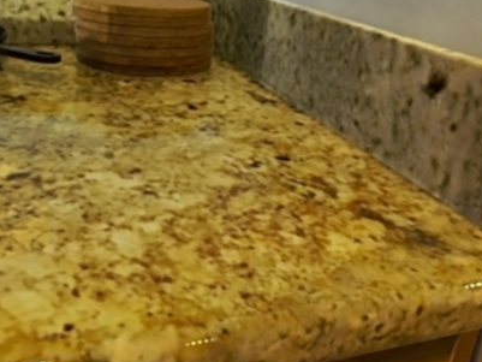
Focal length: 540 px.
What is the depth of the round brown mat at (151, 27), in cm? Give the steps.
Actual size ≈ 16.2 cm
Edges: (79, 25), (212, 30)
Size in pixels = √((212 − 79)² + (30 − 25)²) = 133 px
Depth = focal length × actual size ÷ size in pixels = 540 × 16.2 ÷ 133 = 65.8 cm
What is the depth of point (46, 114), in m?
0.491
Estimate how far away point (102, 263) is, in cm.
28.0
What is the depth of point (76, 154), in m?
0.412
